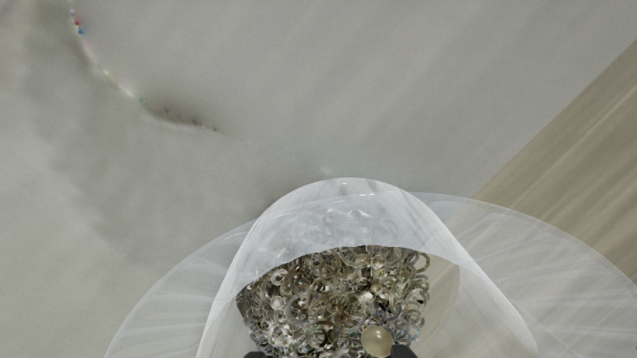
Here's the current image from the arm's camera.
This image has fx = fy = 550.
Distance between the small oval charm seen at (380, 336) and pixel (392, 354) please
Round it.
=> 2 cm
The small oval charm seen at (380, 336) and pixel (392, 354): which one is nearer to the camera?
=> pixel (392, 354)
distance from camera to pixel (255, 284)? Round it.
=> 13 cm
